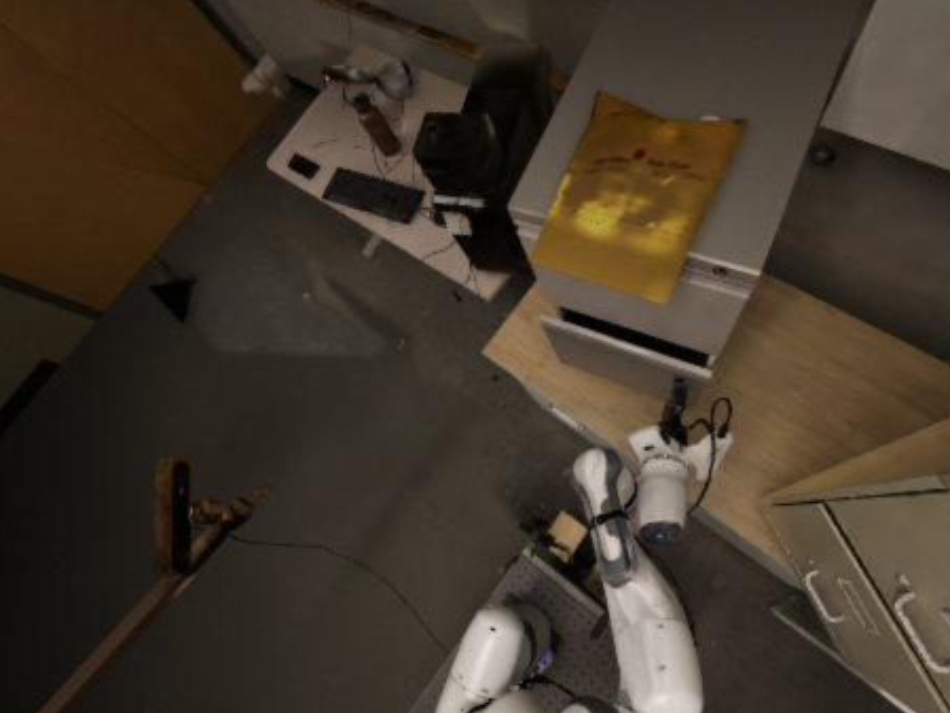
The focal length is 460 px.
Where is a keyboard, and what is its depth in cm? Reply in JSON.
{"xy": [356, 189], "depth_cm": 191.1}
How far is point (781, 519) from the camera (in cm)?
97.1
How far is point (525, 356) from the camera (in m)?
1.380
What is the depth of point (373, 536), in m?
2.254
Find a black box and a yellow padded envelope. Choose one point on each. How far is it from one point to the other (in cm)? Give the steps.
Black box: at (447, 140), depth ≈ 116.9 cm
Yellow padded envelope: at (604, 233), depth ≈ 64.9 cm
Difference in the image plane ≈ 52.0 cm
Depth difference = 116.9 − 64.9 = 52.0 cm
Straight-line distance = √(difference in the image plane² + depth difference²) = √(52.0² + 52.0²) = 73.5 cm
